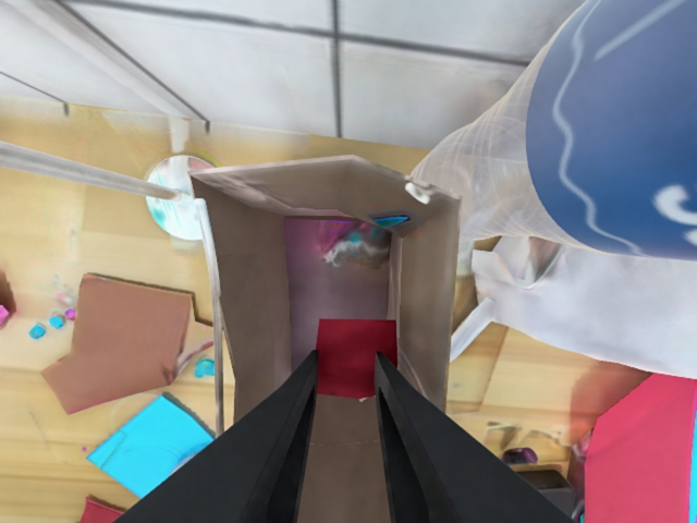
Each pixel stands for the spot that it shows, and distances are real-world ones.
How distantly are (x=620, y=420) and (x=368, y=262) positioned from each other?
0.249 m

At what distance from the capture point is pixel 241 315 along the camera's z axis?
3.27 inches

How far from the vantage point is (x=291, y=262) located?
6.06 inches

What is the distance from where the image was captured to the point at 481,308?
155 mm

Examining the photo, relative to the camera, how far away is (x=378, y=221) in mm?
97

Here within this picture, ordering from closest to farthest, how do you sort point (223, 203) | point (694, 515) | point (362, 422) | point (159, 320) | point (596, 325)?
point (223, 203) → point (596, 325) → point (362, 422) → point (159, 320) → point (694, 515)

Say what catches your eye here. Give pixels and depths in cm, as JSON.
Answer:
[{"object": "red paper scrap", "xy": [345, 377], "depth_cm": 10.1}, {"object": "brown paper sheet", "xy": [110, 349], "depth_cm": 17.1}, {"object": "white stand", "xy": [175, 216], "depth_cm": 15.7}]

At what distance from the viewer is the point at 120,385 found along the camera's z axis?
174 mm

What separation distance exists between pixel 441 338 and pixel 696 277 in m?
0.109

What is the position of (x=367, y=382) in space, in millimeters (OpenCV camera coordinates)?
(9, 60, 102)

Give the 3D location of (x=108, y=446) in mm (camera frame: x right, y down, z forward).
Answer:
(-215, 165, 183)

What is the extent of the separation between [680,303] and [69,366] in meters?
0.389

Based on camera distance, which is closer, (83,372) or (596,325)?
(596,325)

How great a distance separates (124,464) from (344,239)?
0.287 meters

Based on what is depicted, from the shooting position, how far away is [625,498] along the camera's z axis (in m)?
0.186

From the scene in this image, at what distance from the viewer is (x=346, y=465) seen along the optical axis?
0.111 m

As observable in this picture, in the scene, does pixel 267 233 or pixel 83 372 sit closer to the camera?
pixel 267 233

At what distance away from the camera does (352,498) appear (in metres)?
0.097
